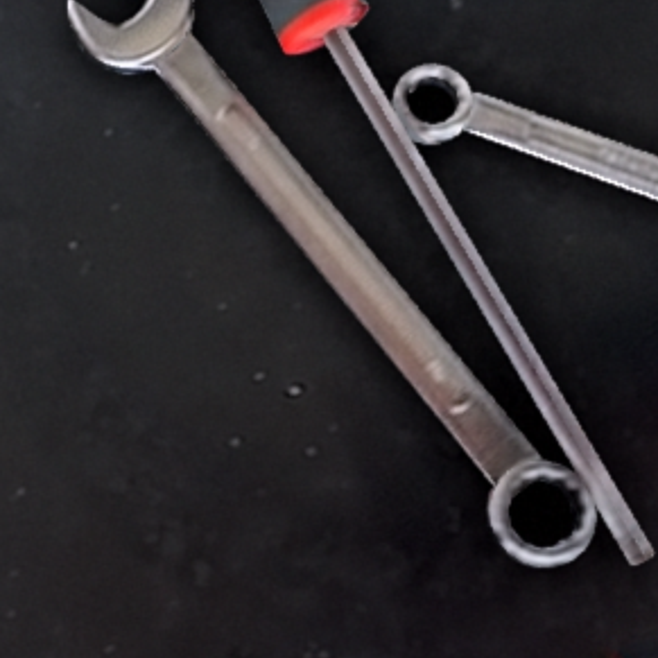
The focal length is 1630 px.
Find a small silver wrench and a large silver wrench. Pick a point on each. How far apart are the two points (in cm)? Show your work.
Small silver wrench: pixel (652, 175), depth ≈ 40.3 cm
Large silver wrench: pixel (252, 157), depth ≈ 41.1 cm
Offset in the image plane ≈ 9.9 cm
Depth offset = 41.1 - 40.3 = 0.8 cm
Straight-line distance = sqrt(offset in the image plane^2 + depth offset^2) = sqrt(9.9^2 + 0.8^2) = 9.9 cm
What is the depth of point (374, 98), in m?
0.401
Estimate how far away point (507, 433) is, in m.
0.391
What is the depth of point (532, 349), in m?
0.388
